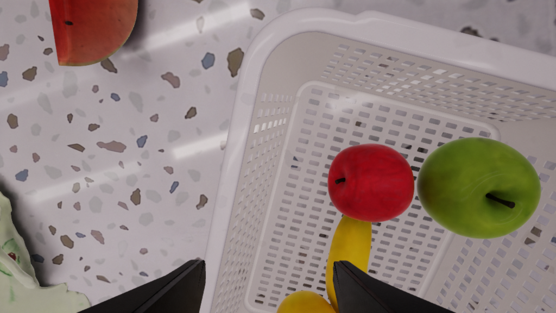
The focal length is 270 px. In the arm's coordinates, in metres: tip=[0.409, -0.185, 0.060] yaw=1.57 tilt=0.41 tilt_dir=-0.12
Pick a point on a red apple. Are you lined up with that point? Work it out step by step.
Red apple: pixel (355, 191)
Where the gripper would land: (283, 179)
Offset right in the picture ~ 0.057 m
Offset up in the picture ~ 0.016 m (measured parallel to the ground, though from here the point appears below the landing spot)
Picture right, in the arm's axes = (cos(yaw), sin(yaw)) = (cos(1.57), sin(1.57)) = (0.001, 1.000)
Picture up, in the arm's axes = (-sin(yaw), cos(yaw)) = (-1.000, 0.001)
Move = offset right * picture right + offset up * picture up = 0.057 * (0.001, 1.000) + 0.016 * (-1.000, 0.001) = (-0.016, 0.057) m
Goal = tip + move = (0.409, -0.185) + (-0.016, 0.057) = (0.393, -0.128) m
Length of the move = sqrt((-0.016)**2 + 0.057**2) = 0.059 m
Lined up (within 0.02 m)? 0.059 >= 0.02, so no
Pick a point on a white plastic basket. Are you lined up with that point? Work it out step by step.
White plastic basket: pixel (287, 74)
Where the gripper would land: (283, 179)
Offset right in the picture ~ 0.003 m
Offset up in the picture ~ 0.101 m
Picture right, in the arm's axes = (cos(yaw), sin(yaw)) = (cos(1.57), sin(1.57)) = (0.001, 1.000)
Picture up, in the arm's axes = (-sin(yaw), cos(yaw)) = (-1.000, 0.001)
Move = offset right * picture right + offset up * picture up = 0.003 * (0.001, 1.000) + 0.101 * (-1.000, 0.001) = (-0.101, 0.003) m
Goal = tip + move = (0.409, -0.185) + (-0.101, 0.003) = (0.308, -0.182) m
Length of the move = sqrt((-0.101)**2 + 0.003**2) = 0.101 m
Lined up (within 0.02 m)? 0.101 >= 0.02, so no
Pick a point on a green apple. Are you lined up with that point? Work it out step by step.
Green apple: pixel (466, 171)
Where the gripper would land: (283, 179)
Offset right in the picture ~ 0.133 m
Offset up in the picture ~ 0.034 m
Picture right, in the arm's axes = (cos(yaw), sin(yaw)) = (cos(1.57), sin(1.57)) = (0.001, 1.000)
Picture up, in the arm's axes = (-sin(yaw), cos(yaw)) = (-1.000, 0.001)
Move = offset right * picture right + offset up * picture up = 0.133 * (0.001, 1.000) + 0.034 * (-1.000, 0.001) = (-0.034, 0.133) m
Goal = tip + move = (0.409, -0.185) + (-0.034, 0.133) = (0.375, -0.052) m
Length of the move = sqrt((-0.034)**2 + 0.133**2) = 0.137 m
Lined up (within 0.02 m)? 0.137 >= 0.02, so no
